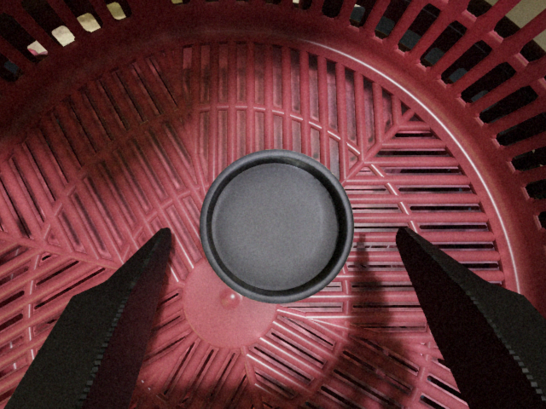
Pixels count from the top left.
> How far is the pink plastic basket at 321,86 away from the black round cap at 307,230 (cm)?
Close to 6.7 centimeters.
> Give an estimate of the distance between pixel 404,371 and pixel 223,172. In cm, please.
That's roughly 10.8 centimeters.
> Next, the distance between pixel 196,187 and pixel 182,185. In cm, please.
Around 0.6 centimeters.
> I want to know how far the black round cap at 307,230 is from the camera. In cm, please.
It's about 11.5 centimeters away.
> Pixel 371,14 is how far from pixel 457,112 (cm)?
They're about 5.5 centimeters apart.
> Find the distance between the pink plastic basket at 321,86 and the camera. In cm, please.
That's 13.5 centimeters.
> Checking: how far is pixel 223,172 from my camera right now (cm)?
It's 10.7 centimeters away.
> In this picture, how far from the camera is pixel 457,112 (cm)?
The depth is 13.1 centimeters.
